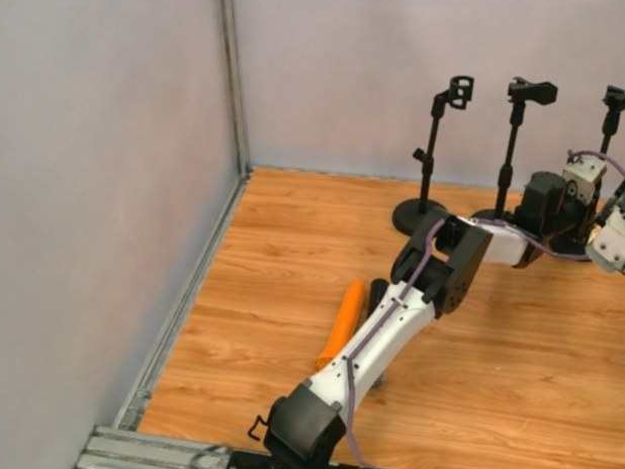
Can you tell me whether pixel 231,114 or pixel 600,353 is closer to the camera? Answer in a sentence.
Pixel 600,353 is in front.
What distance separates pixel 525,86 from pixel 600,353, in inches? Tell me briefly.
Looks like 18 inches.
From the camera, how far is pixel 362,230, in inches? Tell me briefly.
54 inches from the camera.
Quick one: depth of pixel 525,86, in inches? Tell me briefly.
46 inches from the camera.
